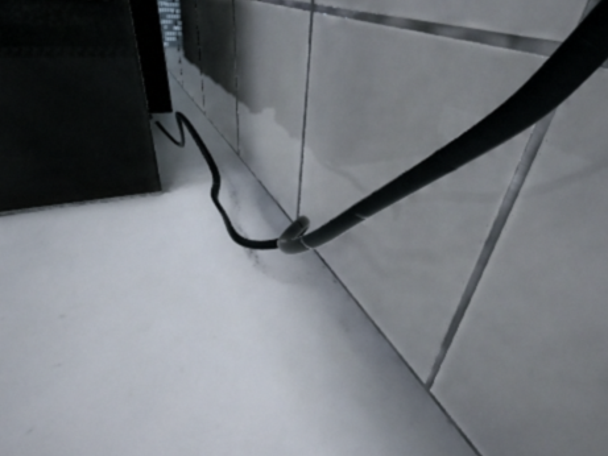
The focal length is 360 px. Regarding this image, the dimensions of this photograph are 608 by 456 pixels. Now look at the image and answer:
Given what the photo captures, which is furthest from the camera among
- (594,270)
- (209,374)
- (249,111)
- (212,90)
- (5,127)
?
(212,90)

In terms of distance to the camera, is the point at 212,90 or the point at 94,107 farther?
the point at 212,90

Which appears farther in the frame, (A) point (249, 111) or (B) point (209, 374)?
(A) point (249, 111)

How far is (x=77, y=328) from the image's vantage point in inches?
10.23

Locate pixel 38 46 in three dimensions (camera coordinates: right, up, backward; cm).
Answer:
(-22.1, 15.2, -30.9)

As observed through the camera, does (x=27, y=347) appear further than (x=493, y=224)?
Yes

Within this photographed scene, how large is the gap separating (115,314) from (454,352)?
237mm

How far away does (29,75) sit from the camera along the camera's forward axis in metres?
0.317

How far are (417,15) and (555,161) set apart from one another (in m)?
0.103

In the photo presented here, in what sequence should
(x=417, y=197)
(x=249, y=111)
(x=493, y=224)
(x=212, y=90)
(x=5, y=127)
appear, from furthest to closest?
(x=212, y=90), (x=249, y=111), (x=5, y=127), (x=417, y=197), (x=493, y=224)

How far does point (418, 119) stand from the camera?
0.191 metres

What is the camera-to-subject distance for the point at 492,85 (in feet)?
0.486

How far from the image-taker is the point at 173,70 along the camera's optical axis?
0.894 meters

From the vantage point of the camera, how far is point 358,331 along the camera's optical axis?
0.270 meters

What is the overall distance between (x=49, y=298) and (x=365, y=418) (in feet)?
0.816

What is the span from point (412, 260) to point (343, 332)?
0.282ft

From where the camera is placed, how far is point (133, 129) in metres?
0.373

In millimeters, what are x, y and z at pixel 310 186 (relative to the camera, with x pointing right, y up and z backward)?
(7, 38, -329)

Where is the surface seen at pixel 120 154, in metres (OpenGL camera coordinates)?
(-0.190, 0.076, -0.381)

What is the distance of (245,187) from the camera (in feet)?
1.476

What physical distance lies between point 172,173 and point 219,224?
0.460 ft

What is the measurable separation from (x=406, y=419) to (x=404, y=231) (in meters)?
0.115

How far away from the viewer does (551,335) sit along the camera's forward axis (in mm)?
145
